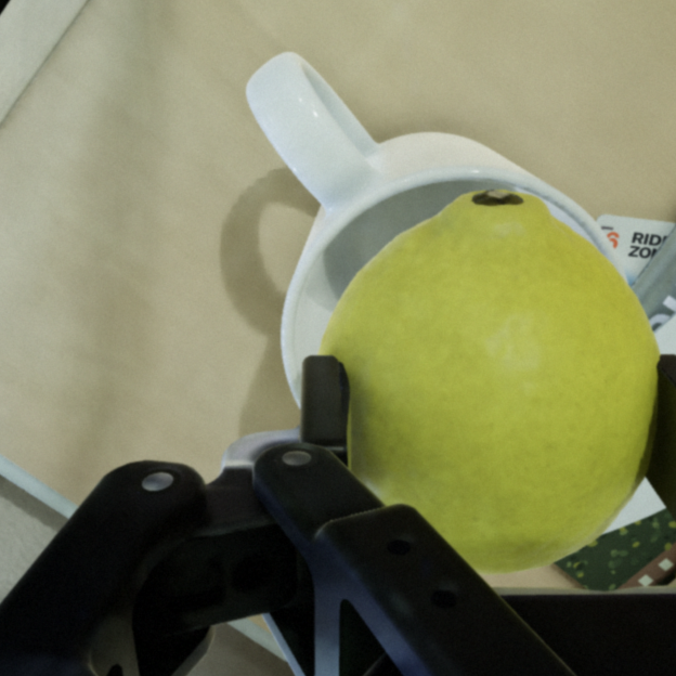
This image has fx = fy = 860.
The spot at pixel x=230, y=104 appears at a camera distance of 0.30 m.
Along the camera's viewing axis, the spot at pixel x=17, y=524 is 0.52 m out.
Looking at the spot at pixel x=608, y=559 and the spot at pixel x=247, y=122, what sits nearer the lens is the spot at pixel x=247, y=122.
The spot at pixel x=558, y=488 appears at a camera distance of 0.14 m.
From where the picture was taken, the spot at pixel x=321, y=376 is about 0.15 m away.
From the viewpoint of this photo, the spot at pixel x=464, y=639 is 0.08 m away.
